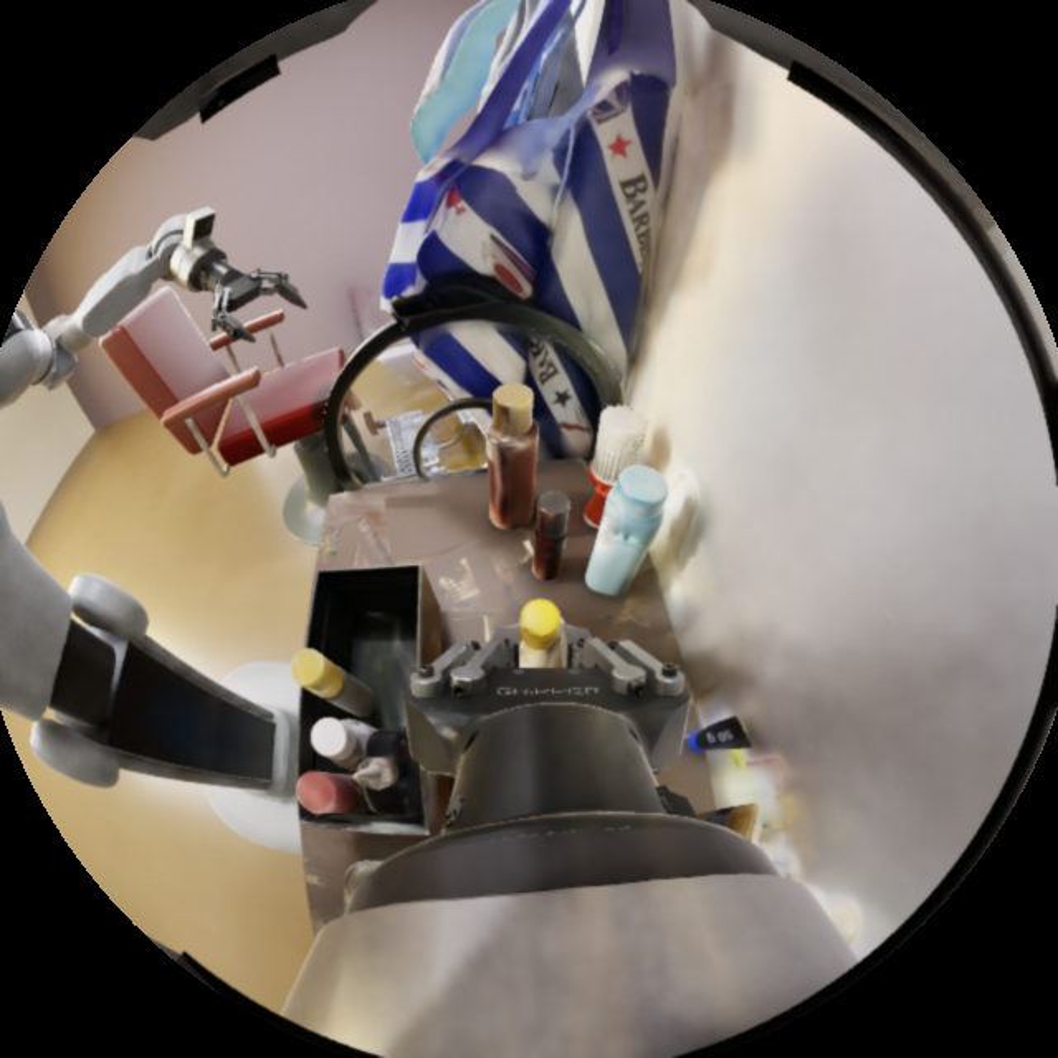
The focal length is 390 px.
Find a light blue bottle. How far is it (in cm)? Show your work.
Pixel: (609, 559)
Endpoints: (598, 534), (644, 555)
Size in pixels = √((644 - 598)² + (555 - 534)²) = 51 px
Real size ≈ 4.8 cm
Depth = focal length × real size / size in pixels = 390 × 4.8 / 51 = 36.7 cm
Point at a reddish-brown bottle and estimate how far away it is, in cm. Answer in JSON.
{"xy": [506, 455], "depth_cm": 37.5}
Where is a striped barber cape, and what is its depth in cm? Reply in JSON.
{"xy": [564, 187], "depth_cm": 24.2}
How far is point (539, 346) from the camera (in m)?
0.408
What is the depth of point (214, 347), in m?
1.072
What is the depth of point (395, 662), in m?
0.363
